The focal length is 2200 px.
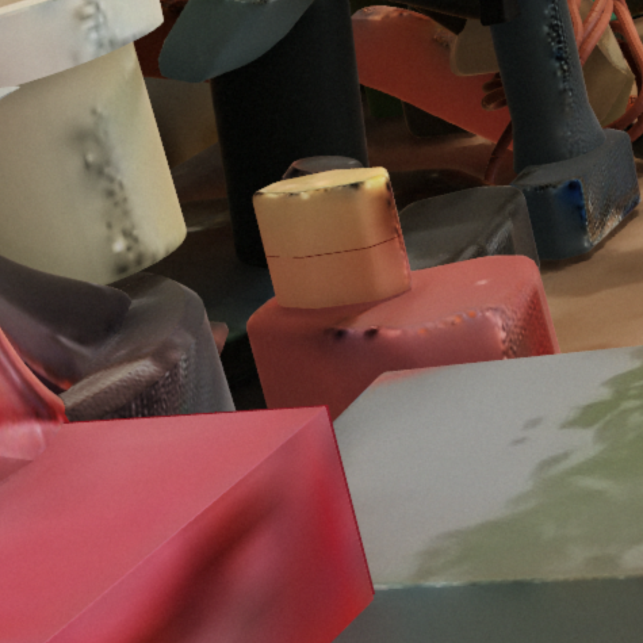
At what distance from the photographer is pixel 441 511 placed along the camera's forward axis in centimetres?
66.7

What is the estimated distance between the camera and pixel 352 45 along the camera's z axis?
1.041m

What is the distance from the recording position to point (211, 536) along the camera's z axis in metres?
0.548

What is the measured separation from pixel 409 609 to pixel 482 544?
30 mm

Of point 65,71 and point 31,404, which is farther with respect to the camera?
point 65,71

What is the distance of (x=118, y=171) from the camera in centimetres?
75.2

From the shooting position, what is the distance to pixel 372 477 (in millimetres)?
706

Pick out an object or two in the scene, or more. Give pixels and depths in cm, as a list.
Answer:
- rectangular block [642, 523]: 62.4 cm

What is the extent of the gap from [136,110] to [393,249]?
126mm

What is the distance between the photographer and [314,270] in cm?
84.4

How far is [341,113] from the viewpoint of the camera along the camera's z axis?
1.034 metres

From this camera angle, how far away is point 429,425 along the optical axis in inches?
29.04

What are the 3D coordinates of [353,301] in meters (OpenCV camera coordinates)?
(0.012, -0.008, 0.844)

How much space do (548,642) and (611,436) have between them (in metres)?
0.099

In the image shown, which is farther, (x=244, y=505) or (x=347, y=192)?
(x=347, y=192)

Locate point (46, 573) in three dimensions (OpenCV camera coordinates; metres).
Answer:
(-0.066, 0.061, 0.529)

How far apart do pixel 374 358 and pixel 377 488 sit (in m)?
0.120
